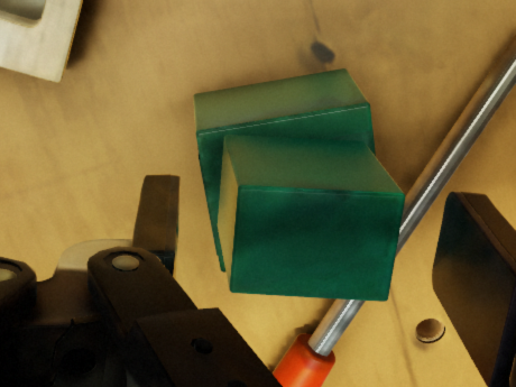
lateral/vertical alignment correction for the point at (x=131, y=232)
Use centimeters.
left: 3.9; down: 2.7

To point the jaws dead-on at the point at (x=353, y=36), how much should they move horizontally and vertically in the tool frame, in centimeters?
right: 1.6; up: 2.7

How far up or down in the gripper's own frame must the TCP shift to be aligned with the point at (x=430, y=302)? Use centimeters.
down: 4.8

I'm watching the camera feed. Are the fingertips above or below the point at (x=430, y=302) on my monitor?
above

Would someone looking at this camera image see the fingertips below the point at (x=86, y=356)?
no

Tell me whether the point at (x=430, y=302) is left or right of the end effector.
right

